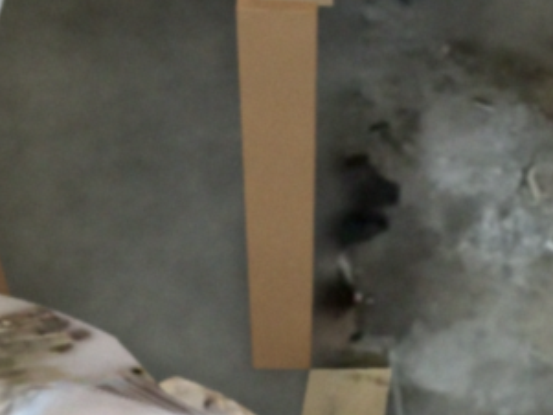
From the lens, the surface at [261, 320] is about 1081 millimetres away.
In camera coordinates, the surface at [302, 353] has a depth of 1116 millimetres.
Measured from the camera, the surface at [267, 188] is 950 millimetres away.
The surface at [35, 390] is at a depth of 868 millimetres.
